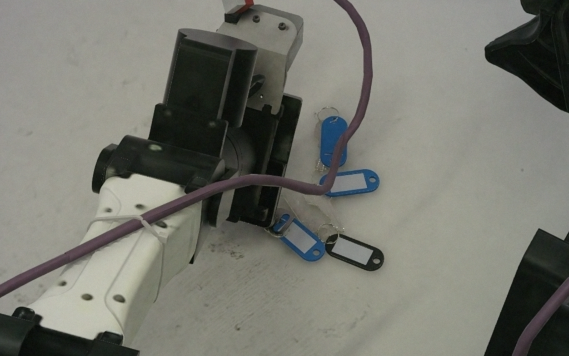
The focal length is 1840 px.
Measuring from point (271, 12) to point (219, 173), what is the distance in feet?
0.64

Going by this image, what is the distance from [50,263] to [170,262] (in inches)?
4.12

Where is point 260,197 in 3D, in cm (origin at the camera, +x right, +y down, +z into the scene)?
(-1.8, 1.4, 138.5)

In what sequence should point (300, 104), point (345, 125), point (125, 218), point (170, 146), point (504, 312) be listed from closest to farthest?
1. point (504, 312)
2. point (125, 218)
3. point (170, 146)
4. point (300, 104)
5. point (345, 125)

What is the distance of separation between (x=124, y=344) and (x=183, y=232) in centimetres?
13.7

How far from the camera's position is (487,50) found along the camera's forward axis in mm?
1266

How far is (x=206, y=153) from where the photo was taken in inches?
48.90

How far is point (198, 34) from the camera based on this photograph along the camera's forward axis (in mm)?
1267

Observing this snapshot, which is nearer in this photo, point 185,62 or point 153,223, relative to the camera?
point 153,223

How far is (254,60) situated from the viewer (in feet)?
4.15

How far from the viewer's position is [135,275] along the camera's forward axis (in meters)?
1.08

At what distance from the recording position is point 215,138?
4.065ft

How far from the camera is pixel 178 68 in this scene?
1235mm

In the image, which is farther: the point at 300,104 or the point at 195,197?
the point at 300,104

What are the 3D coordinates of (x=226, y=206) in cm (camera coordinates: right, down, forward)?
(-3.9, 1.9, 123.3)

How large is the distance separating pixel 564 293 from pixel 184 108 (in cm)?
36.1

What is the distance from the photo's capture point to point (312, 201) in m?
1.49
